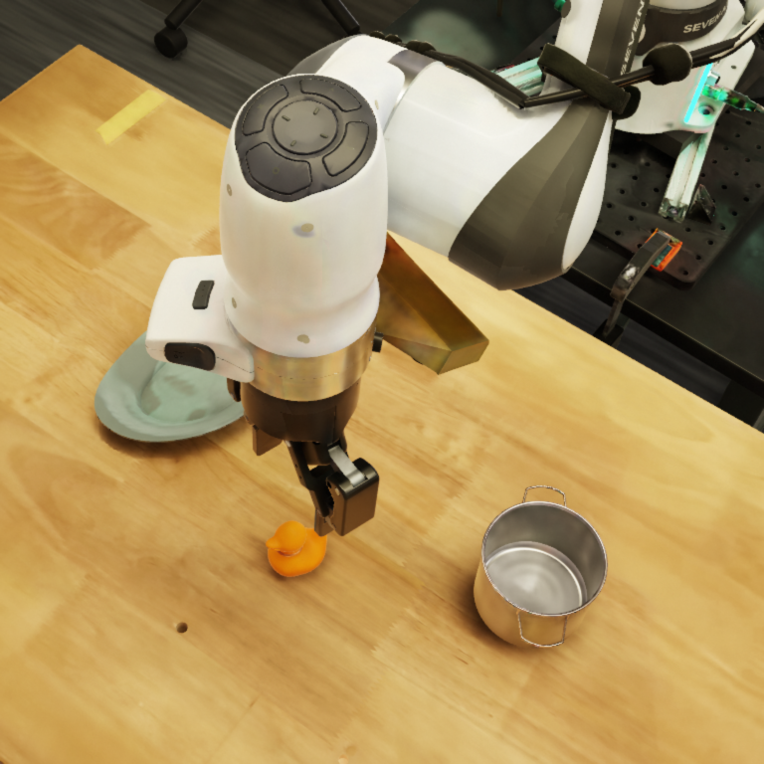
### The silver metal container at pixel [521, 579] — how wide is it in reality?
I'd estimate 11.1 cm.

